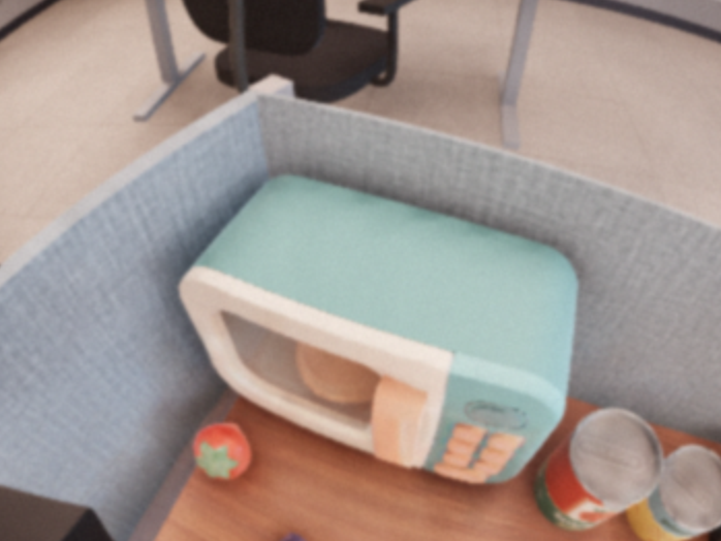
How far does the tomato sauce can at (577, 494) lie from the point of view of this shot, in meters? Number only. 0.254
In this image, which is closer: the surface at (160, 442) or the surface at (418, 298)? surface at (418, 298)
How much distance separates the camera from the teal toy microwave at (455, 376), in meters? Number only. 0.223
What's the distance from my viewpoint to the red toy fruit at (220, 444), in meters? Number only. 0.312
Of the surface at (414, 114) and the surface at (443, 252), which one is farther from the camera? surface at (414, 114)
